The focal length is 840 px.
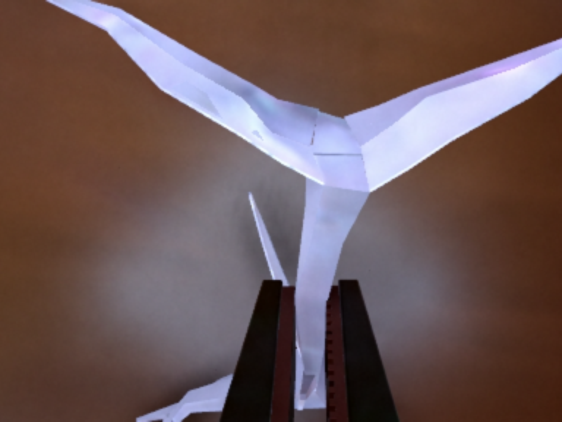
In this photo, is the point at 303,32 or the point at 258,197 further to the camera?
the point at 258,197

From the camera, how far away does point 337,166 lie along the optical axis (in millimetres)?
172

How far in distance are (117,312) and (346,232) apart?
0.466ft

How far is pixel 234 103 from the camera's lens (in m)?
0.170

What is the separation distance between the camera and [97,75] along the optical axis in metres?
0.259

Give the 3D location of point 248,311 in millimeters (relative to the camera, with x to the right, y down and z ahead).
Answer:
(-11, 35, 292)

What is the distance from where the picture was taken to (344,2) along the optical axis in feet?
0.819

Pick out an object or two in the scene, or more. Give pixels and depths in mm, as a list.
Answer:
- lavender crane (341,170): 170 mm

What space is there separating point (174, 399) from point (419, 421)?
9.0 cm

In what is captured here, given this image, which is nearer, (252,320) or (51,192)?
(252,320)

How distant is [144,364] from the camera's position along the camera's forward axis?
0.301 metres

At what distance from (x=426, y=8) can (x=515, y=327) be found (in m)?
0.117

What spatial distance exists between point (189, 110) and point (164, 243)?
1.86 inches

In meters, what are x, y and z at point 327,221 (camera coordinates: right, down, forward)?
(0.009, 0.002, 0.172)

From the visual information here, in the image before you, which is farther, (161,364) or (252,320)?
(161,364)

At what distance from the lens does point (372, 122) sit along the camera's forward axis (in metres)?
0.181

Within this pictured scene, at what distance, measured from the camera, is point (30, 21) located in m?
0.253

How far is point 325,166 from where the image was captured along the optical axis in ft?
0.564
